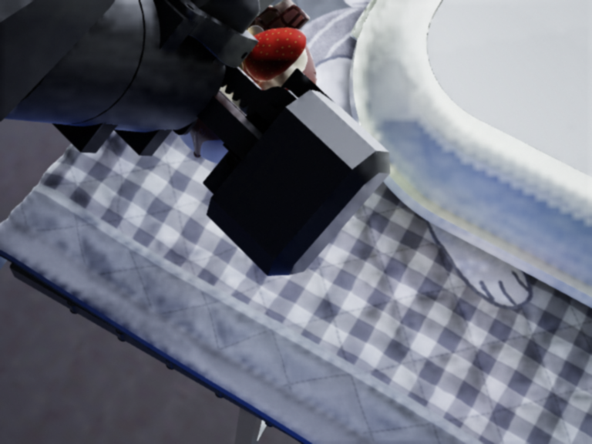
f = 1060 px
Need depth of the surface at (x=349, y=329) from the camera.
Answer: ~55.0 cm.
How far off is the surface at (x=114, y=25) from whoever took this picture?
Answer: ~31.4 cm.
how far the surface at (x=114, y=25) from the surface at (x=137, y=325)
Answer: ~25.4 cm.
